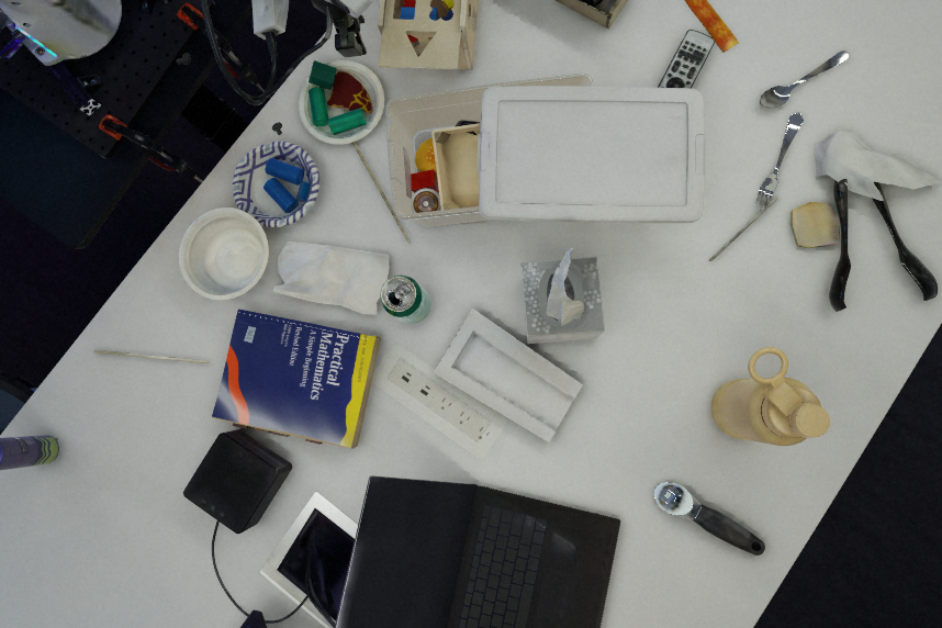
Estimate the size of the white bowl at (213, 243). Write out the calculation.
Physical size ~ 15.4 cm
Edges: (191, 286), (256, 220)
Size in the image = sqrt((256 - 191)**2 + (286 - 220)**2) = 93 px
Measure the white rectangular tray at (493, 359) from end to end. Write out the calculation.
Physical size ~ 21.5 cm
Edges: (452, 340), (567, 409)
Size in the image = sqrt((567 - 452)**2 + (409 - 340)**2) = 134 px
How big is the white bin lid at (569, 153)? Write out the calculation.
Physical size ~ 33.7 cm
Edges: (477, 152), (704, 156)
Size in the image = sqrt((704 - 477)**2 + (156 - 152)**2) = 227 px
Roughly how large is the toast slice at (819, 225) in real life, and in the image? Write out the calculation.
Physical size ~ 7.3 cm
Edges: (790, 225), (839, 225)
Size in the image = 839 - 790 = 49 px
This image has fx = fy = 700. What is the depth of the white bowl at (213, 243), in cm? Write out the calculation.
Depth = focal length * physical size / size in the image = 700 * 15.4 / 93 = 115.9 cm
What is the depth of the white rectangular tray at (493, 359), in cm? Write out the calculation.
Depth = focal length * physical size / size in the image = 700 * 21.5 / 134 = 112.3 cm
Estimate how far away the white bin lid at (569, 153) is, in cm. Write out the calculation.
Depth = focal length * physical size / size in the image = 700 * 33.7 / 227 = 103.9 cm
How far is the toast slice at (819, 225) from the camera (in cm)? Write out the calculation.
Depth = focal length * physical size / size in the image = 700 * 7.3 / 49 = 104.3 cm
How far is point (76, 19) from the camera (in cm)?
102.2
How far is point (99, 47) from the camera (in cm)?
107.5
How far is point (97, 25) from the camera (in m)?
1.05
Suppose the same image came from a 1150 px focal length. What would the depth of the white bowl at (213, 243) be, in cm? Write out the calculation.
Depth = focal length * physical size / size in the image = 1150 * 15.4 / 93 = 190.4 cm
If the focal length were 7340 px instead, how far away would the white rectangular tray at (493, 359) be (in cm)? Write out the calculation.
Depth = focal length * physical size / size in the image = 7340 * 21.5 / 134 = 1177.7 cm
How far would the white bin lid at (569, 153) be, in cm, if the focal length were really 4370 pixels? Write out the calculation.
Depth = focal length * physical size / size in the image = 4370 * 33.7 / 227 = 648.8 cm
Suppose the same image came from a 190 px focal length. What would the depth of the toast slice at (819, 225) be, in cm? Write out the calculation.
Depth = focal length * physical size / size in the image = 190 * 7.3 / 49 = 28.3 cm
